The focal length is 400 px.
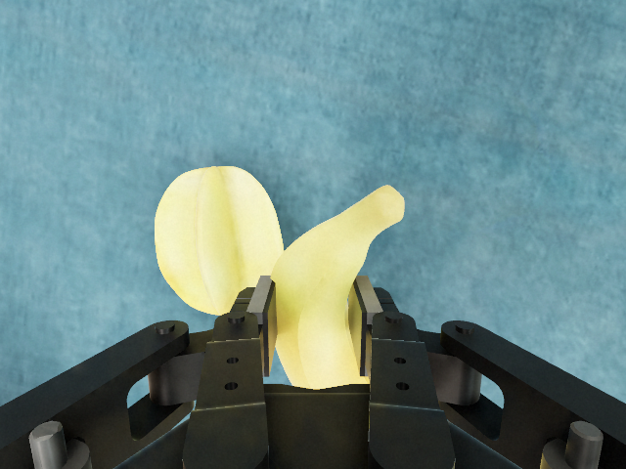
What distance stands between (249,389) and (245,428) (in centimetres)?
1.4

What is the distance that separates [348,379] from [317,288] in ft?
0.153

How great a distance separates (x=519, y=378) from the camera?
8.6 cm

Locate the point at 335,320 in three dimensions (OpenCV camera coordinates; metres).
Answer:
(0.009, 0.032, 0.149)

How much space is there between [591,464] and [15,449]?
10.0 centimetres

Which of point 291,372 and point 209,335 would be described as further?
point 291,372

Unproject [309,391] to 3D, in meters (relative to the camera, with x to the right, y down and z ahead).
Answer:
(-0.001, 0.033, 0.085)

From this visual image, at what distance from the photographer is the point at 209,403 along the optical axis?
70mm

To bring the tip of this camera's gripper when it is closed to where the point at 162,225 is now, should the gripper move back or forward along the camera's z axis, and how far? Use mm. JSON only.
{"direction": "forward", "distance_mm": 50}

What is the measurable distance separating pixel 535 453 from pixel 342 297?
7.5 centimetres

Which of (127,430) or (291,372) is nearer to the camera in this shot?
(127,430)

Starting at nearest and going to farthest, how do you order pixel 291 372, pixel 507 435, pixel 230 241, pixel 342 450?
pixel 342 450 → pixel 507 435 → pixel 291 372 → pixel 230 241

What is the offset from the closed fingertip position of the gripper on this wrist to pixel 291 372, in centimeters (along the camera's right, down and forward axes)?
(-0.9, 2.7, 0.4)

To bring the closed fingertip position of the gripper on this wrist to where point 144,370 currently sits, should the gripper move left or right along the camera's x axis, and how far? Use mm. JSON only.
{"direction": "left", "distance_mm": 40}

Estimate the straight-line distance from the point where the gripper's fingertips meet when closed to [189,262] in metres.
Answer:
0.086

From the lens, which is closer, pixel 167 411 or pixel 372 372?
pixel 372 372

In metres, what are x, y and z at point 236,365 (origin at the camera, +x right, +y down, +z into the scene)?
(-0.016, 0.027, 0.082)

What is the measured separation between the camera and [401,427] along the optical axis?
0.061 m

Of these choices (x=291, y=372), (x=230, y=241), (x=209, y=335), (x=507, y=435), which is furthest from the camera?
(x=230, y=241)

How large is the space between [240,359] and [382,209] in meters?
0.059

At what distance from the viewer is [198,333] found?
4.57 inches

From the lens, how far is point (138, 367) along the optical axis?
0.092 metres

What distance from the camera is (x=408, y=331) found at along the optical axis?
10.7 cm

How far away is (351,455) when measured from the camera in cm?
6.7

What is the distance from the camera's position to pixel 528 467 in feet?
0.282

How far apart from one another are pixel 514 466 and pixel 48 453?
0.079m

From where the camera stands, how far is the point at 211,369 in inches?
3.17
